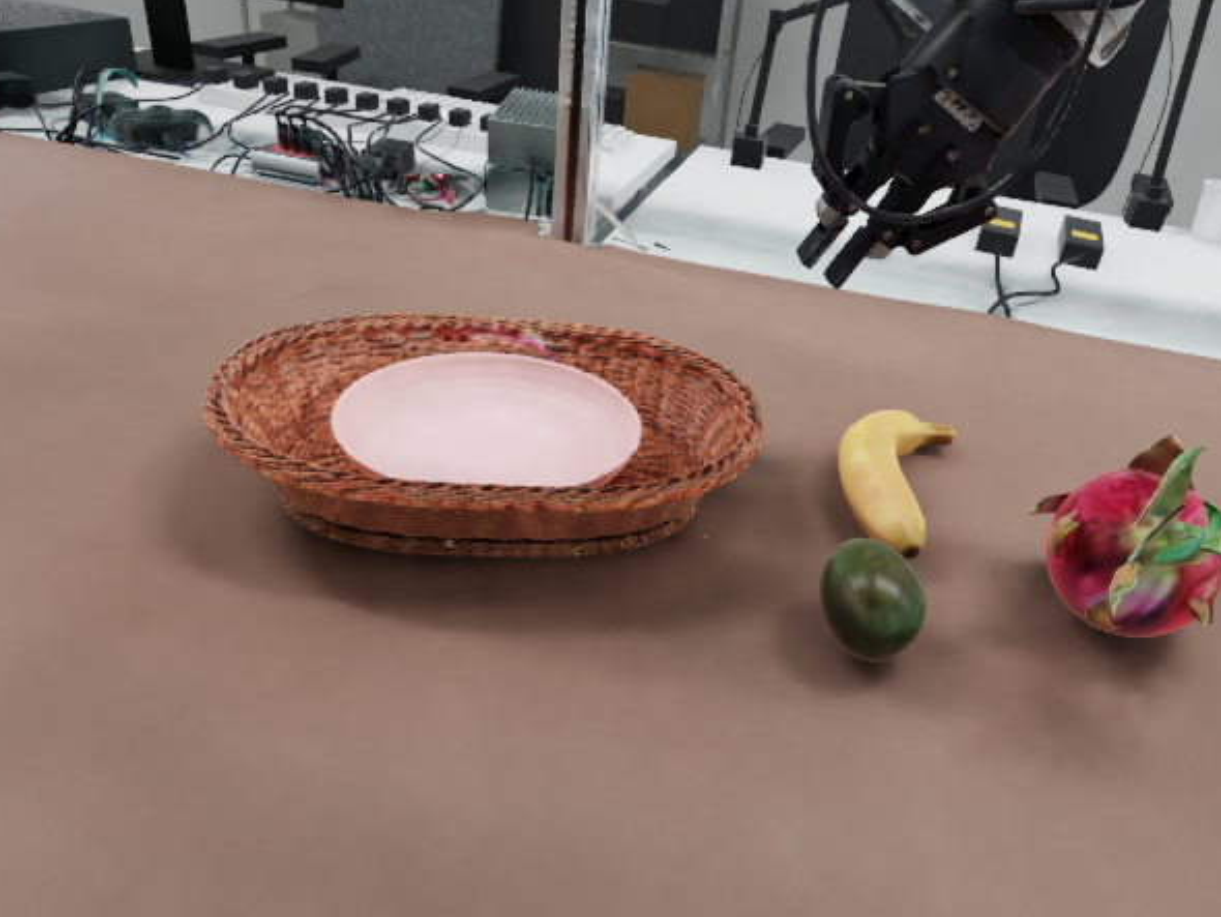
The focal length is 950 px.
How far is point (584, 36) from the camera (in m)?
0.959
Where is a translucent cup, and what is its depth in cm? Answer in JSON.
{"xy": [1217, 203], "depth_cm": 147.6}
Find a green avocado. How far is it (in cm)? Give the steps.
Position in the image: (888, 590)
Endpoints: (827, 556), (912, 641)
Size in pixels = sqrt((912 - 827)**2 + (641 - 556)**2) = 120 px
Physical size ~ 6.7 cm
Depth = focal length * physical size / size in pixels = 950 * 6.7 / 120 = 53.0 cm
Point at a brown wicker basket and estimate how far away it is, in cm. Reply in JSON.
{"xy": [284, 435], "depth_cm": 62.8}
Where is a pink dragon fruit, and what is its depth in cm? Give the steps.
Position in the image: (1139, 530)
Endpoints: (1104, 474), (1195, 620)
Size in pixels = sqrt((1195 - 1104)**2 + (620 - 474)**2) = 172 px
Physical size ~ 9.8 cm
Depth = focal length * physical size / size in pixels = 950 * 9.8 / 172 = 54.1 cm
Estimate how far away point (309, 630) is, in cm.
50.9
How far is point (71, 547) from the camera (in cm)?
54.1
